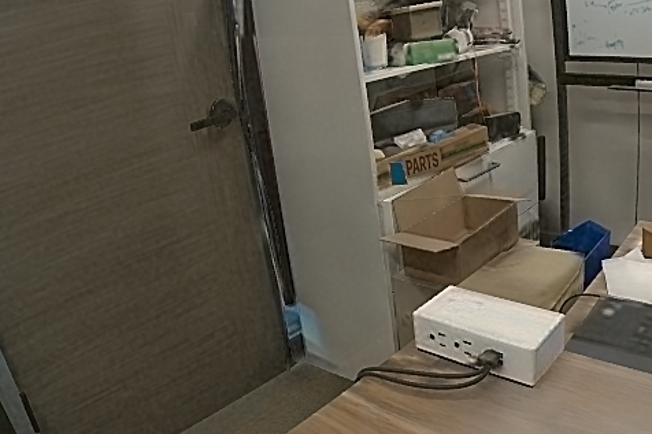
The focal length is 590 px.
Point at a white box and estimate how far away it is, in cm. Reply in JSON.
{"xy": [486, 338], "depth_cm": 52.5}
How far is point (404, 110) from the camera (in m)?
1.69
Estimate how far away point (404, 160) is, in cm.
168.9
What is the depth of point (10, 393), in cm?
130.8
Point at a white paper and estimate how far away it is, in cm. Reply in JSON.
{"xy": [628, 281], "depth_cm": 95.1}
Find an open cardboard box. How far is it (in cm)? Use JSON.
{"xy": [444, 222], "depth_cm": 175.7}
